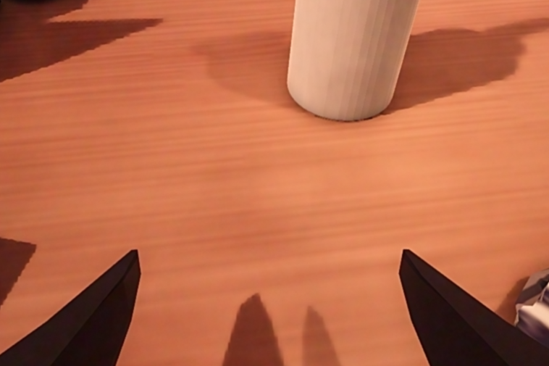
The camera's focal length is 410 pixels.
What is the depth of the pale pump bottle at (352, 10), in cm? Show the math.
Real size ≈ 6.5 cm
Edge pixels: (295, 4), (414, 17)
Apparent size = sqrt((414 - 295)^2 + (17 - 4)^2) = 120 px
Distance = focal length * real size / apparent size = 410 * 6.5 / 120 = 22.2 cm
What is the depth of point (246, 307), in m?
0.182
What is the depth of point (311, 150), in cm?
24.6
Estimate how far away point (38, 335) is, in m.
0.096
